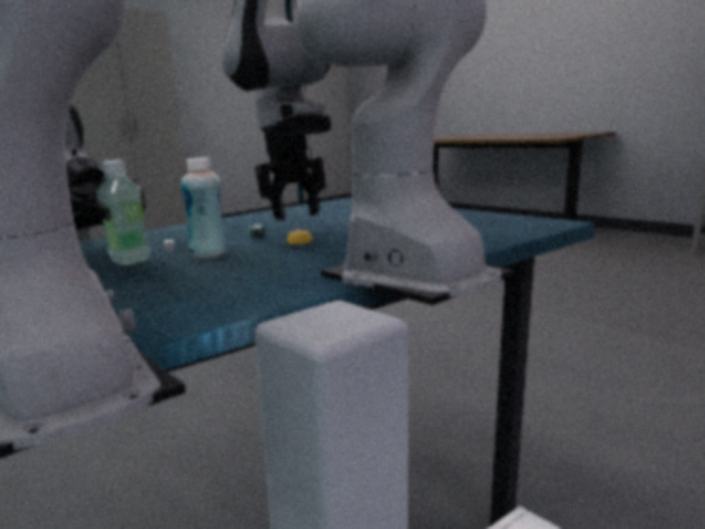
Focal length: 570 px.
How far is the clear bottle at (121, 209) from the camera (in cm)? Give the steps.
Actual size ≈ 14.0 cm
Edges: (116, 174), (130, 264)
Apparent size = sqrt((130 - 116)^2 + (264 - 174)^2) = 91 px
Depth = focal length * actual size / apparent size = 570 * 14.0 / 91 = 87.7 cm
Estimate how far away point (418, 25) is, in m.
0.699
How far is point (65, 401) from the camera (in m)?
0.449
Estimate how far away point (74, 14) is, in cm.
44.4
